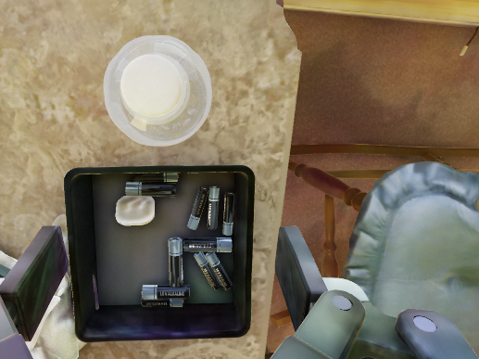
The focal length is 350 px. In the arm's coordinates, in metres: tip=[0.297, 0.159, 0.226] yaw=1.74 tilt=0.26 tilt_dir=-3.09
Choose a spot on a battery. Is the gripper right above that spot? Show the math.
Battery: at (210, 244)
Where the gripper would land: (179, 172)
Gap right in the image ≈ 0.031 m
Gap up in the image ≈ -0.079 m
Image right, in the arm's axes = (cos(yaw), sin(yaw)) = (cos(1.74), sin(1.74)) = (-0.168, 0.986)
Image up, in the arm's axes = (-sin(yaw), cos(yaw)) = (-0.986, -0.168)
Move = gap right × image right + gap up × image up = 0.031 × (-0.168, 0.986) + (-0.079) × (-0.986, -0.168) = (0.073, 0.044) m
New position = tip + move = (0.297, 0.159) + (0.073, 0.044) = (0.370, 0.203) m
Distance to move = √(0.073² + 0.044²) = 0.085 m
Lined up (within 0.02 m)? 0.085 ≥ 0.02, so no
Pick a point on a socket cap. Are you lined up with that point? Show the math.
Socket cap: at (143, 205)
Where the gripper would land: (179, 172)
Gap right in the image ≈ -0.037 m
Gap up in the image ≈ -0.038 m
Image right, in the arm's axes = (cos(yaw), sin(yaw)) = (cos(1.74), sin(1.74)) = (-0.168, 0.986)
Image up, in the arm's axes = (-sin(yaw), cos(yaw)) = (-0.986, -0.168)
Move = gap right × image right + gap up × image up = -0.037 × (-0.168, 0.986) + (-0.038) × (-0.986, -0.168) = (0.044, -0.030) m
New position = tip + move = (0.297, 0.159) + (0.044, -0.030) = (0.341, 0.129) m
Distance to move = √(0.044² + (-0.030)²) = 0.053 m
Lined up (within 0.02 m)? 0.053 ≥ 0.02, so no
